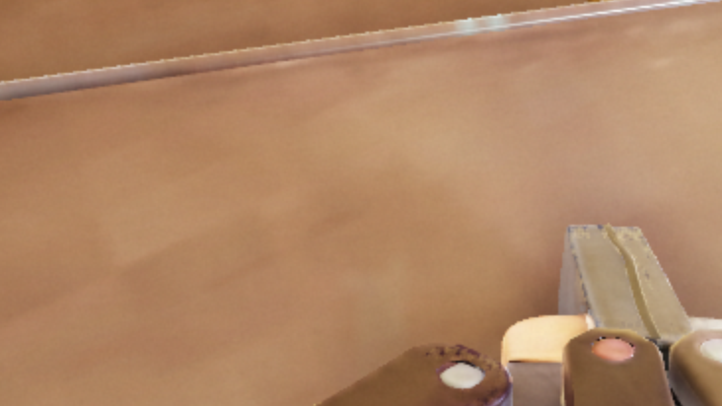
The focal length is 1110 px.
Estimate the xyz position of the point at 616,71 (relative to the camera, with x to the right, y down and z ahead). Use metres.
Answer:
(0.050, -0.026, 0.217)

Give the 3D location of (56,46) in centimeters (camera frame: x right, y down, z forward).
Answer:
(-7.6, -3.9, 28.2)

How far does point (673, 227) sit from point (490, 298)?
3.7cm

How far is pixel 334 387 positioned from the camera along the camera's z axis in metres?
0.170

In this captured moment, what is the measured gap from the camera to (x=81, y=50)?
28.2 cm

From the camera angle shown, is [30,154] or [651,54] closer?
[30,154]

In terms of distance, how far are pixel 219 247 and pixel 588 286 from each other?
6.5 centimetres

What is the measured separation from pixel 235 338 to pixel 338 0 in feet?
0.477

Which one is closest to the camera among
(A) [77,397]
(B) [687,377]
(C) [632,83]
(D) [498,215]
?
(B) [687,377]

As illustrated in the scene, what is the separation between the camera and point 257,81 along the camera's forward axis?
212 millimetres

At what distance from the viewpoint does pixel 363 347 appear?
175mm

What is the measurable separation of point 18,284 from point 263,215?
0.134ft

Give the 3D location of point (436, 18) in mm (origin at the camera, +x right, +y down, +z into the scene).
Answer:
(20, -49, 296)

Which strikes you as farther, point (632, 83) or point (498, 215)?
point (632, 83)

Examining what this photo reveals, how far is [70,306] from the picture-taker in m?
0.178

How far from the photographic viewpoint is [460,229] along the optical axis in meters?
0.190

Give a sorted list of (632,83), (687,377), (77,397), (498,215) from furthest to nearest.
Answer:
1. (632,83)
2. (498,215)
3. (77,397)
4. (687,377)

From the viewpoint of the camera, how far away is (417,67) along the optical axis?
0.709ft

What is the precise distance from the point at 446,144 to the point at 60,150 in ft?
0.226

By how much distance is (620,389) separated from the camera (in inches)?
4.69

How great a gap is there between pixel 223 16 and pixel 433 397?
19.2cm

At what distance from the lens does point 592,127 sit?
0.207 metres

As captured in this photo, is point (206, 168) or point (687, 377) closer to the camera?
point (687, 377)
